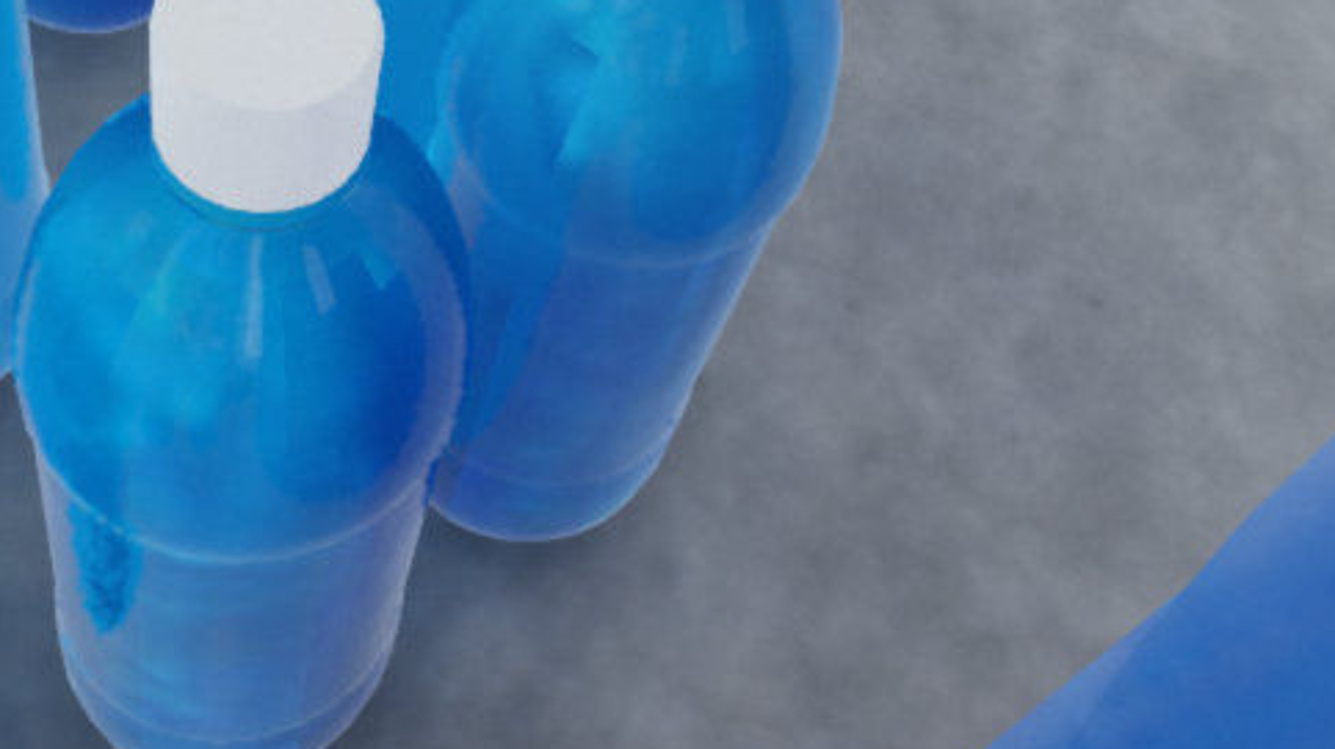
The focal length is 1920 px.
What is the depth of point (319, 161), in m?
0.26
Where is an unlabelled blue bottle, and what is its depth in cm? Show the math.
Pixel: (714, 81)
Edges: (437, 89), (823, 138)
Span in the image = √((823 − 437)² + (138 − 89)²) = 389 px
Real span ≈ 7.3 cm
Distance from the camera = focal length × real span ÷ span in the image = 1920 × 7.3 ÷ 389 = 36.0 cm
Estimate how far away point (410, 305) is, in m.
0.29
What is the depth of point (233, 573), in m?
0.32
